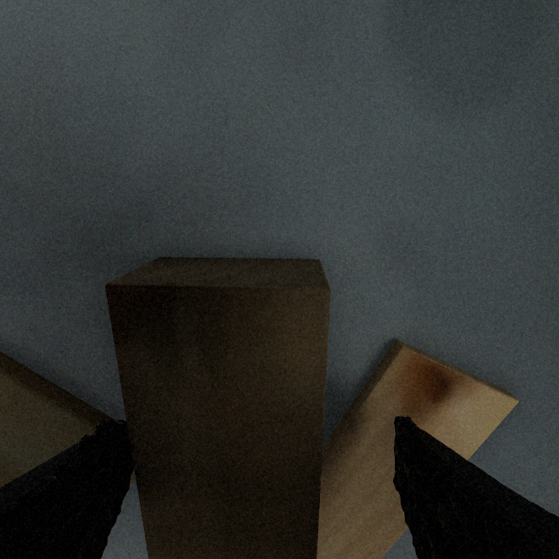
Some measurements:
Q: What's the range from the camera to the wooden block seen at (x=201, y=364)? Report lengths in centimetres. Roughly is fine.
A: 7 cm
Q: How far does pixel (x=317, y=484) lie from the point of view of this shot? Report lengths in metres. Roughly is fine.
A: 0.08 m
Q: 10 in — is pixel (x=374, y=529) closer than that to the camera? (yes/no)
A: Yes
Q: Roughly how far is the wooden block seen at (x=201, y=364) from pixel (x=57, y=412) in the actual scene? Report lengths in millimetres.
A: 69 mm
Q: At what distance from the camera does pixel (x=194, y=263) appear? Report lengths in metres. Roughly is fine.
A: 0.08 m
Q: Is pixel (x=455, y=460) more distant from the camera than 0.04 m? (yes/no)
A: Yes
